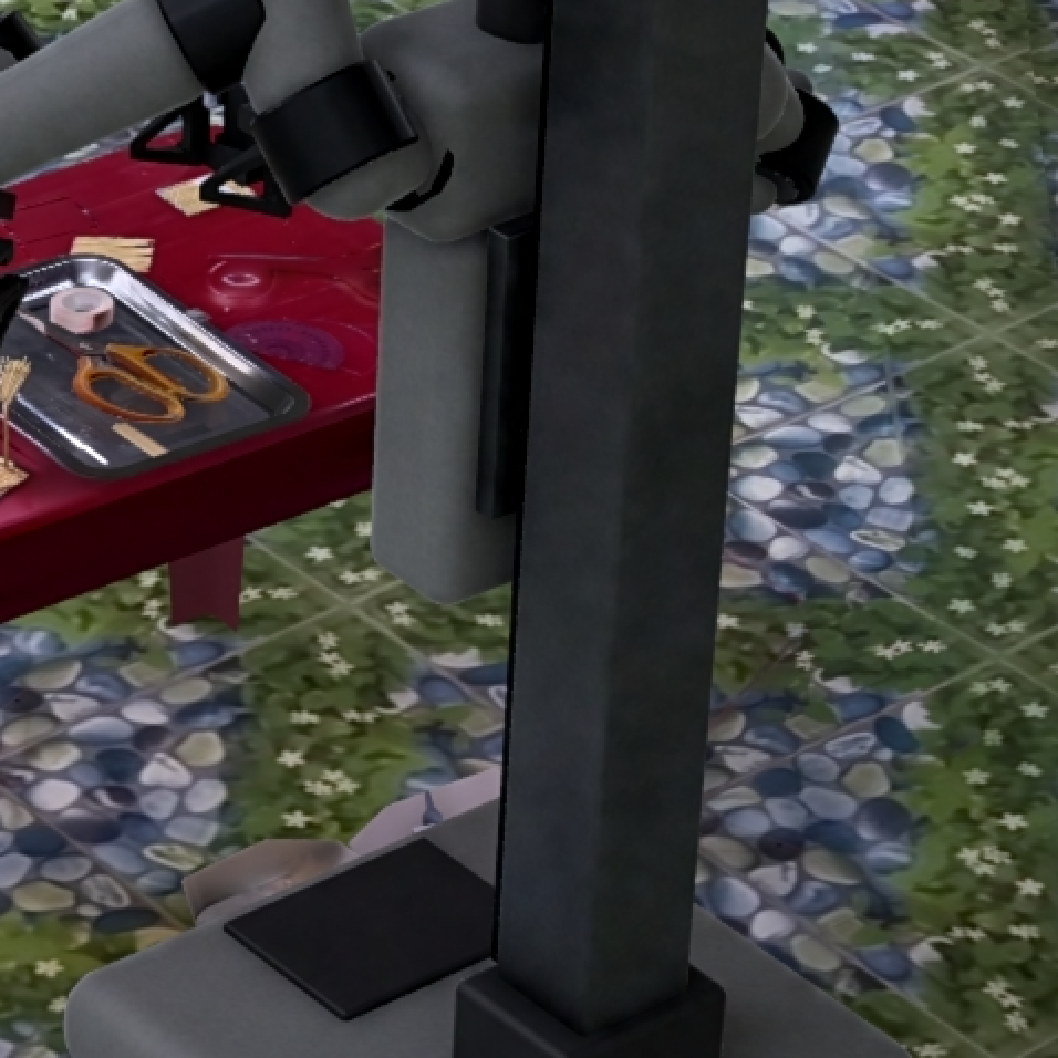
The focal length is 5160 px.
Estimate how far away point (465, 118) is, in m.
3.376
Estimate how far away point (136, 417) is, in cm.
387.5
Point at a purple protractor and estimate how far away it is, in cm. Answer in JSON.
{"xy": [268, 339], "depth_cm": 401.5}
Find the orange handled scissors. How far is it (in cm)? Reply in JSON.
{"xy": [218, 381], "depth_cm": 392.0}
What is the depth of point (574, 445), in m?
3.442
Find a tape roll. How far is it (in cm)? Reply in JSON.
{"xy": [98, 308], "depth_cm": 401.5}
